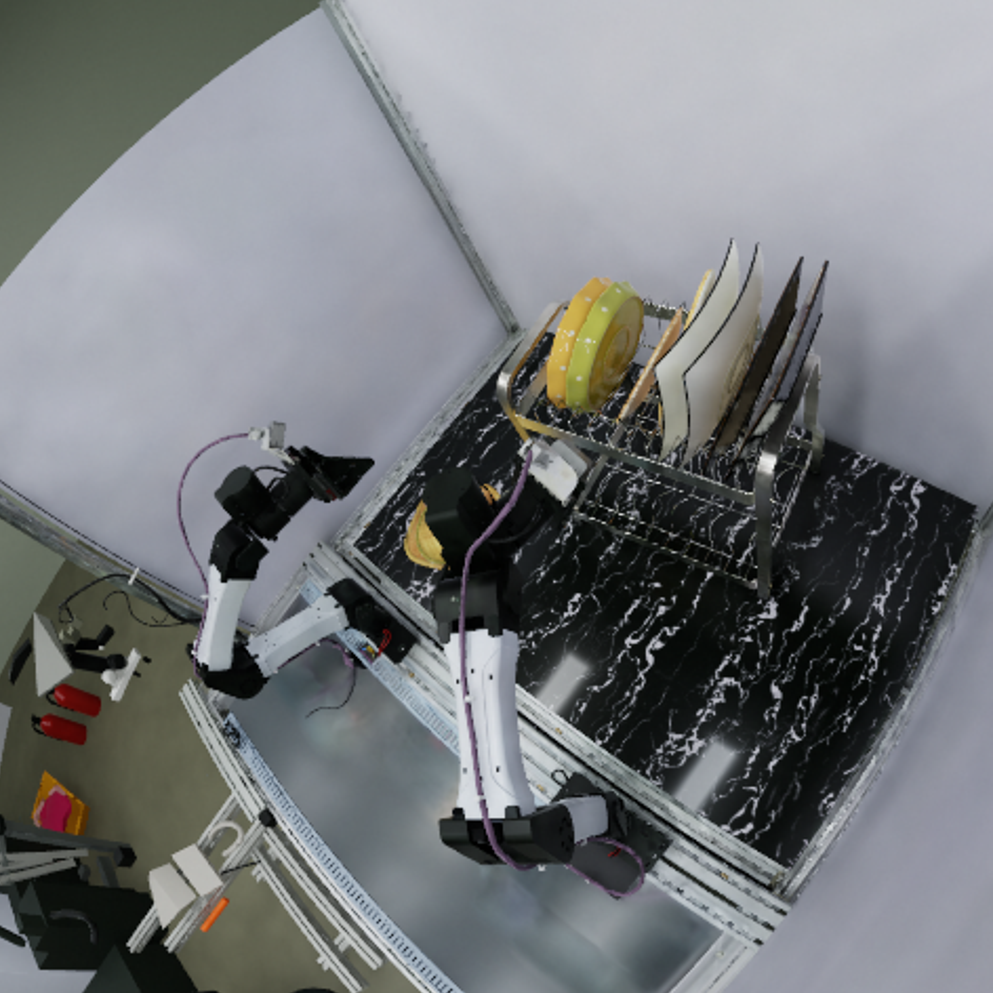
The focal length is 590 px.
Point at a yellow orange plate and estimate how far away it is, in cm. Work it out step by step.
Location: (566, 346)
Edges: (552, 401), (594, 278)
Span in the image = √((594 − 552)² + (401 − 278)²) = 130 px
Actual span ≈ 17.5 cm
Depth = focal length × actual span / span in the image = 590 × 17.5 / 130 = 79.4 cm
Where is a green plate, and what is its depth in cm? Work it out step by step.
Location: (621, 314)
Edges: (584, 410), (627, 281)
Span in the image = √((627 − 584)² + (410 − 281)²) = 136 px
Actual span ≈ 18.4 cm
Depth = focal length × actual span / span in the image = 590 × 18.4 / 136 = 79.8 cm
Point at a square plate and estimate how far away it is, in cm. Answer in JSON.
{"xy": [792, 371], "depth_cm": 54.9}
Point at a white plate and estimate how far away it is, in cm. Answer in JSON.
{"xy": [710, 377], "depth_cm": 57.7}
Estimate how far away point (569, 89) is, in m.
0.76
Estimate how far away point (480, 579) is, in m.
0.56
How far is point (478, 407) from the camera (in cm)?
139.8
